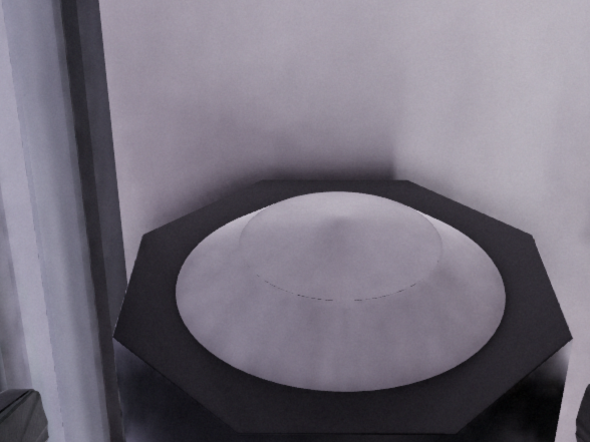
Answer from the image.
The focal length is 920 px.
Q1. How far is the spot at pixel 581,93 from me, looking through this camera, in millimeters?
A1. 161 mm, roughly.

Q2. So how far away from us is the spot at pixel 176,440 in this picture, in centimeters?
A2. Looks like 13 cm.

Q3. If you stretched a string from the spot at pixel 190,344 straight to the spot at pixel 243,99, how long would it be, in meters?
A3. It comes to 0.05 m.

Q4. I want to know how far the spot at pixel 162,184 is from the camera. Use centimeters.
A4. Depth: 17 cm.

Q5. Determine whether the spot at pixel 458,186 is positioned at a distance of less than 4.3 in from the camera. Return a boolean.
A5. false

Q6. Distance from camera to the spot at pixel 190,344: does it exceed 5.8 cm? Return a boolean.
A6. true

